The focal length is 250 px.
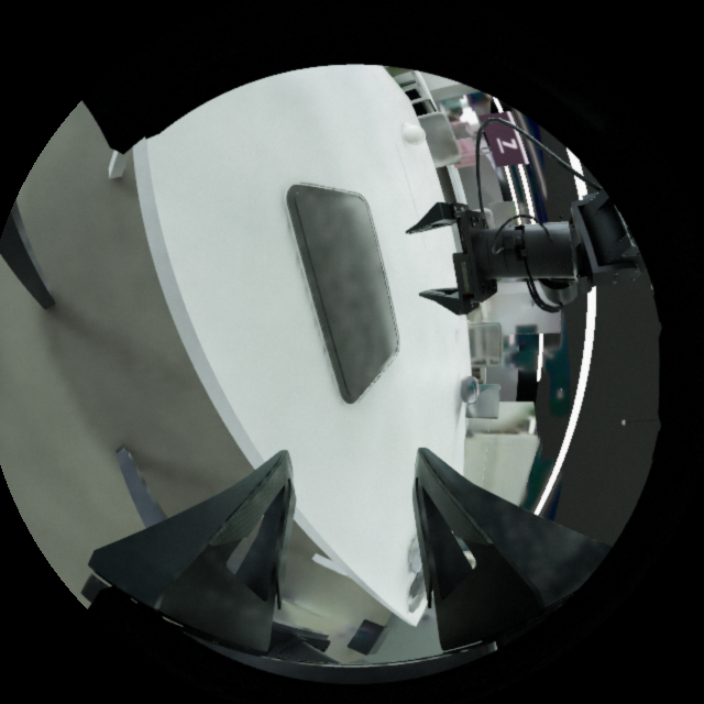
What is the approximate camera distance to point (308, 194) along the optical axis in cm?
21.0

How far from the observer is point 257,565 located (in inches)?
2.41

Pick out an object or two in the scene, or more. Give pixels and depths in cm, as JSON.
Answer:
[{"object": "thin rectangular slab", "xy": [360, 353], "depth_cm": 28.3}]

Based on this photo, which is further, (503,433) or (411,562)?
(503,433)

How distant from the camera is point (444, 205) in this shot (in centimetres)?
23.6

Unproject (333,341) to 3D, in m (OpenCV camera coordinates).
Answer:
(-0.017, -0.010, 0.242)

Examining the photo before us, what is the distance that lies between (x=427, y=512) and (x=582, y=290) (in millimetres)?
321

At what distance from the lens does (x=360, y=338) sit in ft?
0.930

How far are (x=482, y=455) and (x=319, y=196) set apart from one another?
1.335 meters

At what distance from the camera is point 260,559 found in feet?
0.208

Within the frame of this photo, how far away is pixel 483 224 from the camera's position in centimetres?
24.6

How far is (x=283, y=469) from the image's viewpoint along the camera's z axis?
0.083 metres

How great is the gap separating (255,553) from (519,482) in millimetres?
1524

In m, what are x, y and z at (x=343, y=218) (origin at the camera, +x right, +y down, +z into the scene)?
(-0.009, -0.151, 0.261)

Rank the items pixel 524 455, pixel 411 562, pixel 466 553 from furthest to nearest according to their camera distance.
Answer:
pixel 524 455 → pixel 466 553 → pixel 411 562

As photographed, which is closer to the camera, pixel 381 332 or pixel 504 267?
pixel 504 267

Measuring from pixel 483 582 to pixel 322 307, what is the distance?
0.225 meters

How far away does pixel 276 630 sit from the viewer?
11.6cm
